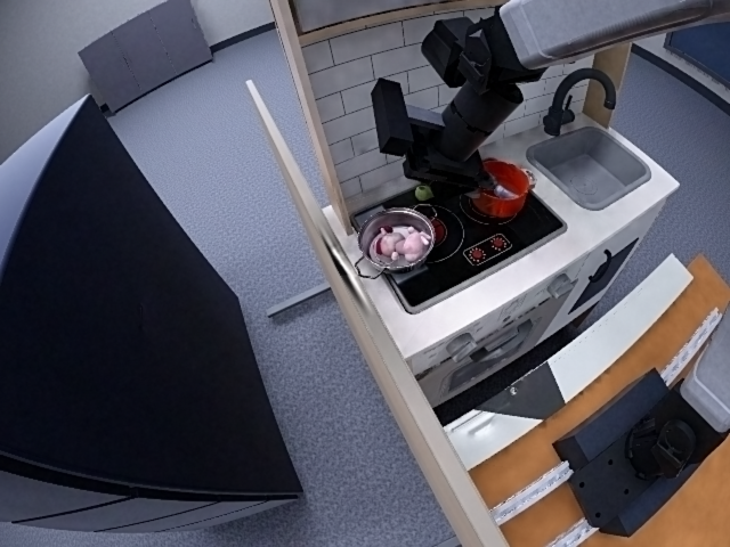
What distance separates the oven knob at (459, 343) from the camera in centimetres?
About 42.0 cm.

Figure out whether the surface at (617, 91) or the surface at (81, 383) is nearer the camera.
The surface at (81, 383).

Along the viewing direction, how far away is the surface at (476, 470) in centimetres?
About 35.0 cm.

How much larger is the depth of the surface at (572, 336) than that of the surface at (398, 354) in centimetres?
About 74.2 cm.

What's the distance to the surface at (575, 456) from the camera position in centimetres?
About 29.5 cm.

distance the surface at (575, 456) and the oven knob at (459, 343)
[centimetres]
About 20.0 cm.

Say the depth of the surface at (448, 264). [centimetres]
About 43.3 cm.

